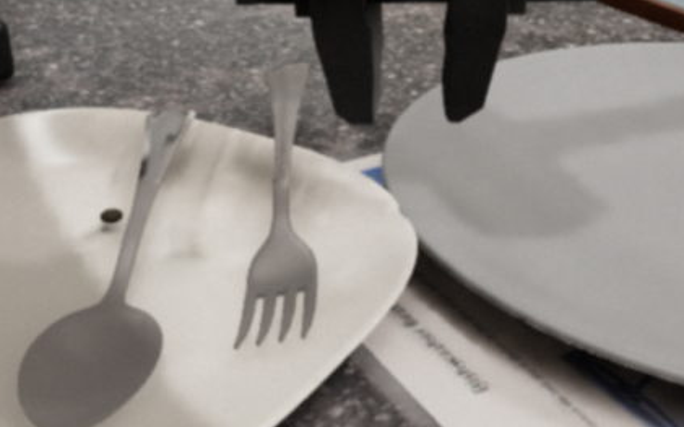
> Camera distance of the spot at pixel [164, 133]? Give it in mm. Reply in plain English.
The camera's distance to the spot at pixel [164, 133] comes out to 381 millimeters.
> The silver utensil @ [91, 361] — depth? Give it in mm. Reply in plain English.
The depth of the silver utensil @ [91, 361] is 278 millimeters.
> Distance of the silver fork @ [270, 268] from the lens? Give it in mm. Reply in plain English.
The distance from the camera to the silver fork @ [270, 268] is 316 millimeters.
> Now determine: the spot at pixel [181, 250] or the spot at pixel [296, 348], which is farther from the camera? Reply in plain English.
As for the spot at pixel [181, 250] and the spot at pixel [296, 348], the farther away is the spot at pixel [181, 250].
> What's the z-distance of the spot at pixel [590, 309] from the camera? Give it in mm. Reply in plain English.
Along the camera's viewing axis, the spot at pixel [590, 309] is 292 millimeters out.
